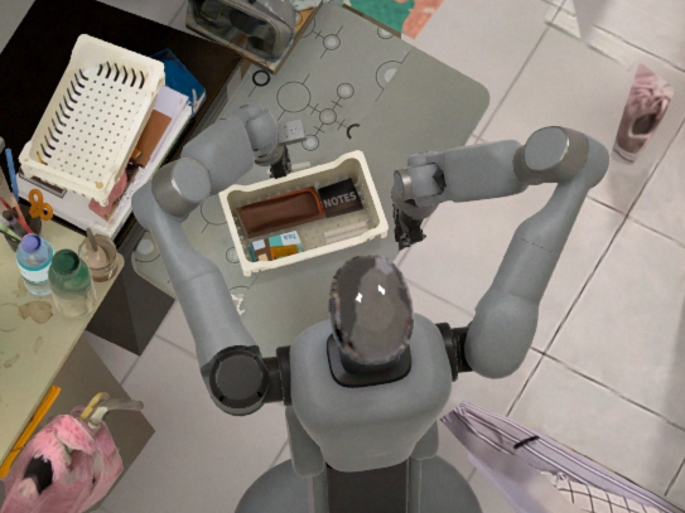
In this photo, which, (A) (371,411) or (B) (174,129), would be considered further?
(B) (174,129)

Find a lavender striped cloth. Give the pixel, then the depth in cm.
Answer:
(579, 485), 481.9 cm

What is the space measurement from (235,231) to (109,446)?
1.808ft

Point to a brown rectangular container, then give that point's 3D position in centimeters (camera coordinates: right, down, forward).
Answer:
(297,211), at (-9.1, -9.1, 448.1)

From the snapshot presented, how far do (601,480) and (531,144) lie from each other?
125.0 cm

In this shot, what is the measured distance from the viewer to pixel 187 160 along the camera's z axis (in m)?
3.86

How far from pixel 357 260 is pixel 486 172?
484 millimetres

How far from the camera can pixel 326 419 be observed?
369.1cm

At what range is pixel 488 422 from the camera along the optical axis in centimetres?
487.3

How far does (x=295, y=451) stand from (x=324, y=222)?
605mm

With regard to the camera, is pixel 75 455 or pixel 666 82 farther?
pixel 666 82

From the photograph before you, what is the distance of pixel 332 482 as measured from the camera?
4.16m

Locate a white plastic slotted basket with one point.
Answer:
[350,167]

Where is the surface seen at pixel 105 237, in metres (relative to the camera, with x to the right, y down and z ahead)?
(-0.467, -0.037, 4.378)

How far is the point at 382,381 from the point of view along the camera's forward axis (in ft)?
12.12

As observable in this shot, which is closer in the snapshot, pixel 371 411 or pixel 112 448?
pixel 371 411

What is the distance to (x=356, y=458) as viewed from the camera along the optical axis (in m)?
3.90

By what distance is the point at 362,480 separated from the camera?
13.696 ft

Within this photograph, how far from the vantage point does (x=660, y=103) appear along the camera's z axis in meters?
5.35

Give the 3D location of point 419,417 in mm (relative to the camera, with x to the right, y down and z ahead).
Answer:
(128, 270, 3717)

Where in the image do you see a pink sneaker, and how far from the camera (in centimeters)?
[637, 130], 530.0 centimeters
